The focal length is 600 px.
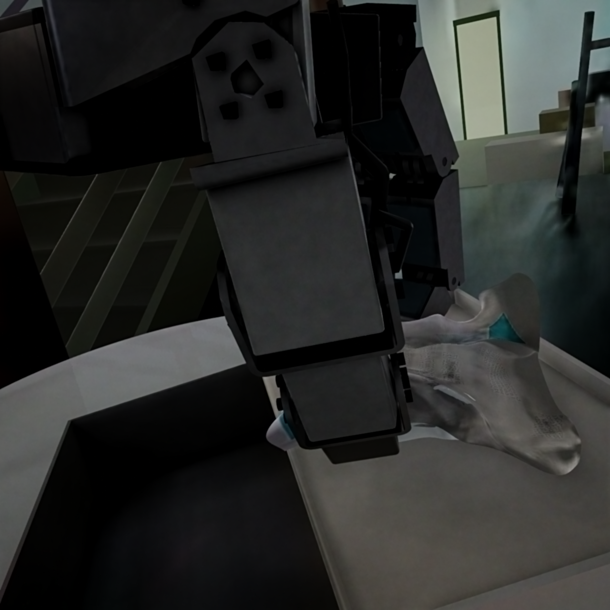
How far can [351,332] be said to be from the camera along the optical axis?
14.1 cm

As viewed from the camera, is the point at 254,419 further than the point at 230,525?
Yes

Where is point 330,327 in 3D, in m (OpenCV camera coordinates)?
(0.006, 0.005, 0.141)

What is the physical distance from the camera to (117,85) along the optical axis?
0.12 m

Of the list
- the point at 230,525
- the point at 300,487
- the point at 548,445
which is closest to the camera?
the point at 548,445

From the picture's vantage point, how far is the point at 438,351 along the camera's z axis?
8.63 inches

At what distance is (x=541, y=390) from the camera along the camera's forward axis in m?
0.20

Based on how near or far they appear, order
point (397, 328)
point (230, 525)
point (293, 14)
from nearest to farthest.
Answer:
point (293, 14), point (397, 328), point (230, 525)

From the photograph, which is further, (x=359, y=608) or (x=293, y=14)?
(x=359, y=608)

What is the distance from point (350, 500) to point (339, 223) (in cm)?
13.3

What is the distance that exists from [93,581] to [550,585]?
239 millimetres

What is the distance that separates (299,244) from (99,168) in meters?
0.05

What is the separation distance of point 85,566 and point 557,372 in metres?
0.26

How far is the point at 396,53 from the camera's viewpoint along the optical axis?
221mm

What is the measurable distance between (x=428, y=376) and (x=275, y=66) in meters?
0.12

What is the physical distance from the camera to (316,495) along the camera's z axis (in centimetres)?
23.3

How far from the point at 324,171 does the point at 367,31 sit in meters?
0.09

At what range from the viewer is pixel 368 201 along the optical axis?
28.0 centimetres

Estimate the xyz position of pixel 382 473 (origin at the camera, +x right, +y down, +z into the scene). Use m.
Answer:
(0.031, 0.067, 0.239)

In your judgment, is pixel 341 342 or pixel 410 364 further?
pixel 410 364

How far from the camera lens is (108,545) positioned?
331 mm

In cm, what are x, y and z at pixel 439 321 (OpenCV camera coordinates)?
(5.6, 0.7, 25.1)

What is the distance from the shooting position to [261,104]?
0.383 feet
